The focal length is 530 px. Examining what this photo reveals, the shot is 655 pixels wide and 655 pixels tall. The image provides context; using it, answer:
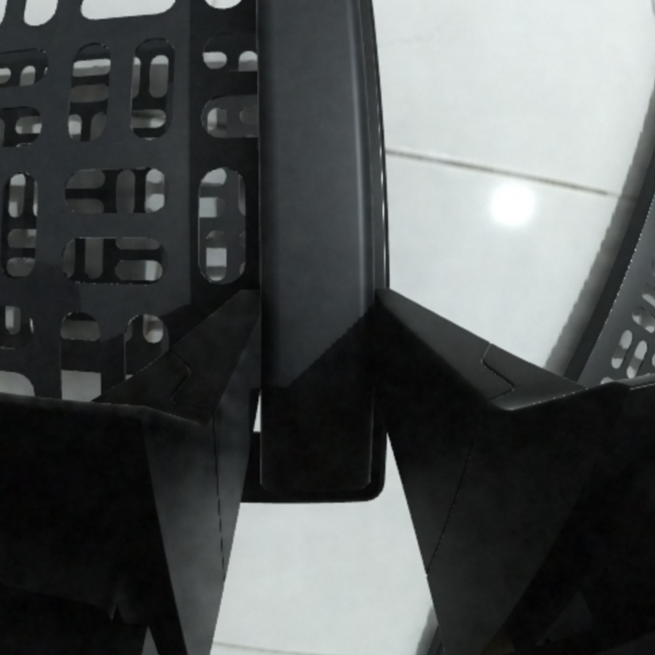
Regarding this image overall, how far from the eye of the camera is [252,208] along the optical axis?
127mm

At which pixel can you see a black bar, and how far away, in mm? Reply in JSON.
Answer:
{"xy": [336, 166], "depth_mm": 97}

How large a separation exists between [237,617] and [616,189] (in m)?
0.445

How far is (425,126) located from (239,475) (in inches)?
13.08

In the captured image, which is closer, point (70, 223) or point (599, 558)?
point (599, 558)

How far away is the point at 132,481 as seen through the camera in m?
0.038

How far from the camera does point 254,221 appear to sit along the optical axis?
12.7 cm

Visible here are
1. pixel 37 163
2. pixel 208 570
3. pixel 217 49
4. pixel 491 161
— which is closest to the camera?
pixel 208 570

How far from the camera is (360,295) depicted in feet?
0.329

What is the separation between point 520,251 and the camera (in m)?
0.375

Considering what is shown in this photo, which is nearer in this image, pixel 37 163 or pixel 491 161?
pixel 37 163

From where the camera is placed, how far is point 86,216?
124 millimetres

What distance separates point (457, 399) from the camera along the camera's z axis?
7.0 centimetres

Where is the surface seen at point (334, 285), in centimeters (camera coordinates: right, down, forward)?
(0.1, -0.8, 9.9)

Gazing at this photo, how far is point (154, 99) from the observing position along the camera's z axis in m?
0.286

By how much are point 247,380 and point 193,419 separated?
28 millimetres

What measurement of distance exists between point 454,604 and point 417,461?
0.024 metres

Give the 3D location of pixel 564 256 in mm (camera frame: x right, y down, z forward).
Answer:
(182, -45, 379)
